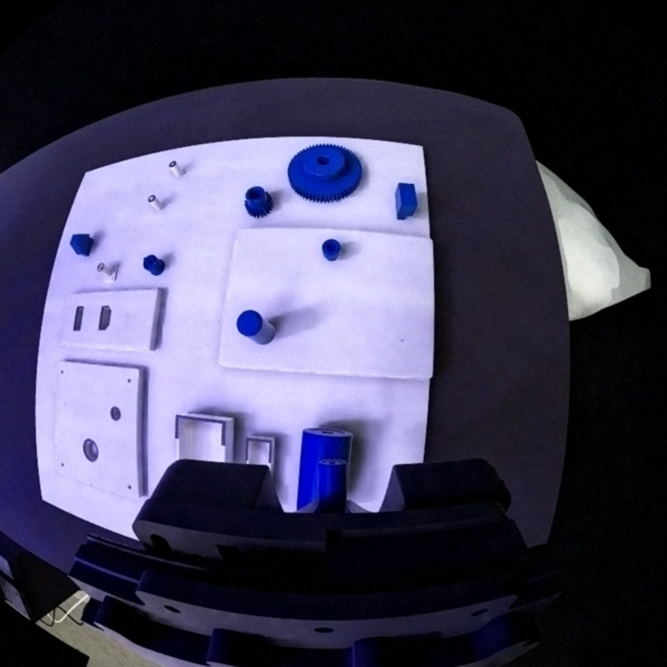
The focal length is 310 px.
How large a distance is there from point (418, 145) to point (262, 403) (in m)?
0.270

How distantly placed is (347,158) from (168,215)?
0.166 metres

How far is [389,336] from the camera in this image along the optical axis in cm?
21.0

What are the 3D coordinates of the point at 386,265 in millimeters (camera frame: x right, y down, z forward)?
(38, -49, 218)

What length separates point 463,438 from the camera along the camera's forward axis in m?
0.217

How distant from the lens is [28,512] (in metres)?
0.197

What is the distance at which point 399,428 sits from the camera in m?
0.213

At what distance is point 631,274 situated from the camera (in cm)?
45.4

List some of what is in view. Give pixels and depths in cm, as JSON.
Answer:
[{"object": "blue cylinder", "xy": [265, 331], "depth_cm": 18.7}]

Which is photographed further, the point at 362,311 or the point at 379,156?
the point at 379,156

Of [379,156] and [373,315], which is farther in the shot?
[379,156]

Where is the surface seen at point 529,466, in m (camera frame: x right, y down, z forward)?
(0.169, 0.110, 0.212)

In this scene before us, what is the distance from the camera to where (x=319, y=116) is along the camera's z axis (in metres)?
0.268

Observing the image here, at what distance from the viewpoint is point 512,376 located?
22.5 centimetres

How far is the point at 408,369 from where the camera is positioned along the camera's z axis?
0.206 m

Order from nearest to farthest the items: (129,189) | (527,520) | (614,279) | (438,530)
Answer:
(438,530) < (527,520) < (129,189) < (614,279)

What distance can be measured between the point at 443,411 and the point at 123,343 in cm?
26.2

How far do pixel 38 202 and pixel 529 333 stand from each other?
0.603 metres
